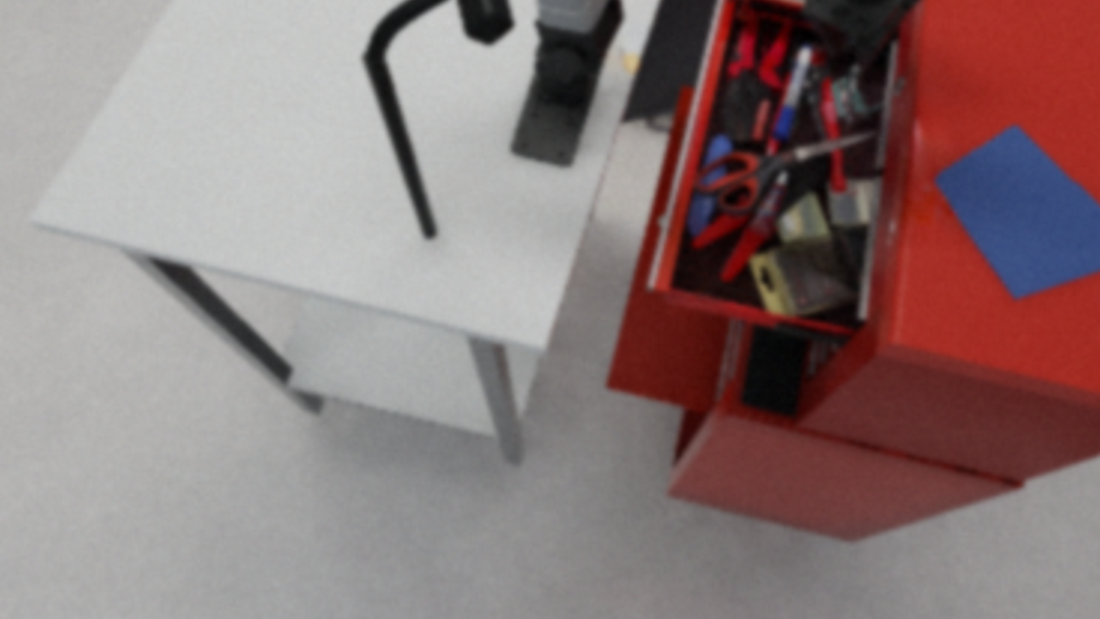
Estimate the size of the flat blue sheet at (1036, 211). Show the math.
Actual span ≈ 14.3 cm
Endpoints: (986, 142), (1083, 277)
Span in the image = sqrt((1083 - 986)^2 + (277 - 142)^2) = 166 px
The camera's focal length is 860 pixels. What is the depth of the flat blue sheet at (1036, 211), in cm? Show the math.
Distance = focal length * actual span / span in the image = 860 * 14.3 / 166 = 74.1 cm
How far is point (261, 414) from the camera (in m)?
1.645
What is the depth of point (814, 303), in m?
0.854
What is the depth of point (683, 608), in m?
1.568
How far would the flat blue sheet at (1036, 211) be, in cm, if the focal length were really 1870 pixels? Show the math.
Distance = focal length * actual span / span in the image = 1870 * 14.3 / 166 = 161.1 cm
